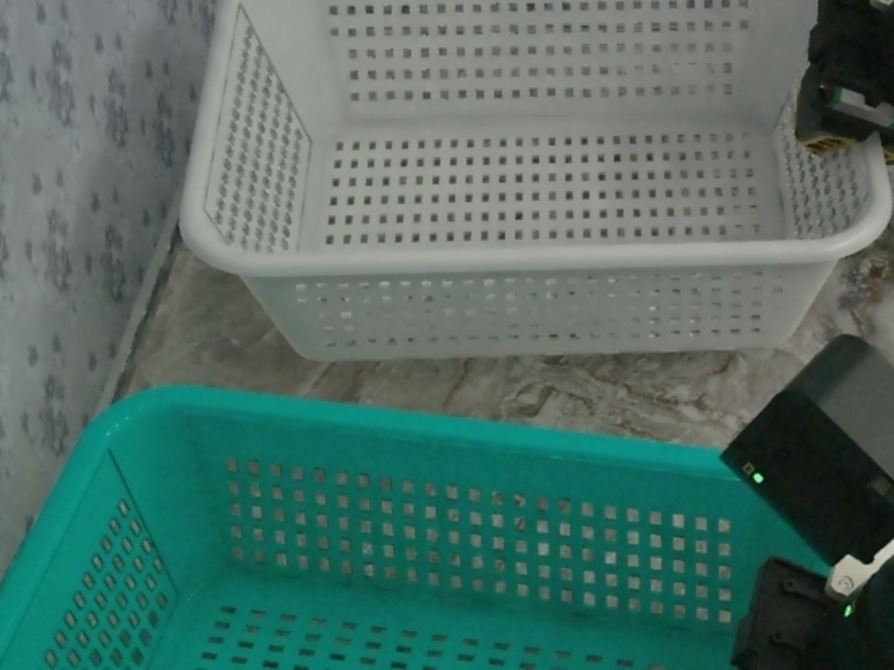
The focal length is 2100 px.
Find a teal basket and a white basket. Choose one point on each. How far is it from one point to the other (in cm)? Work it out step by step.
Teal basket: pixel (187, 473), depth: about 98.6 cm
White basket: pixel (279, 277), depth: about 102.7 cm
Difference across the image: about 9.7 cm
Depth difference = 102.7 - 98.6 = 4.1 cm
Total distance = sqrt(difference across the image^2 + depth difference^2) = sqrt(9.7^2 + 4.1^2) = 10.5 cm
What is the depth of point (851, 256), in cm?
122.4
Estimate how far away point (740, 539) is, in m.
0.96
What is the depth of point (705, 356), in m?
1.17
